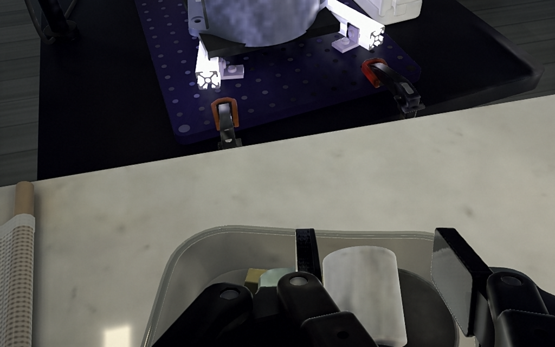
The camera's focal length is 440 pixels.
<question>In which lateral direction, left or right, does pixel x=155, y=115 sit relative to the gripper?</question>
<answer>Left</answer>
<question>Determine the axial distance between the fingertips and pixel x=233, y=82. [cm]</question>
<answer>38.6cm</answer>
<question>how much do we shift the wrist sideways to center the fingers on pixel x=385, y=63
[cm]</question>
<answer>Right: 8.1cm</answer>
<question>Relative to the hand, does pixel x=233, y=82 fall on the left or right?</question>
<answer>Left</answer>
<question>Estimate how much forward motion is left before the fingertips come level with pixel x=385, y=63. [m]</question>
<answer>0.387m</answer>
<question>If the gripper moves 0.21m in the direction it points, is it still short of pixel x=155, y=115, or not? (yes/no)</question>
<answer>Yes</answer>
